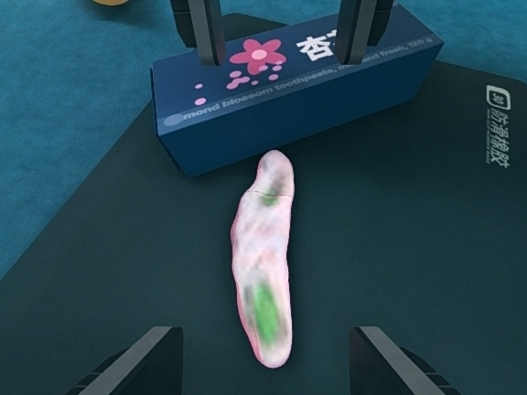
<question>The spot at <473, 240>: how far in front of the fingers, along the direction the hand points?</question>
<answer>6.5 centimeters</answer>
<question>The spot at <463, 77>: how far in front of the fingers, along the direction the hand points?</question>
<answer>11.0 centimeters</answer>
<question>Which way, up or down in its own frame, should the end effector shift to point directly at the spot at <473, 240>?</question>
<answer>up</answer>
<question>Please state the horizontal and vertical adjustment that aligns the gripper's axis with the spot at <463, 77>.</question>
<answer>14.2 centimeters to the right and 14.2 centimeters up</answer>
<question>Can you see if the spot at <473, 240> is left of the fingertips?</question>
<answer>no</answer>
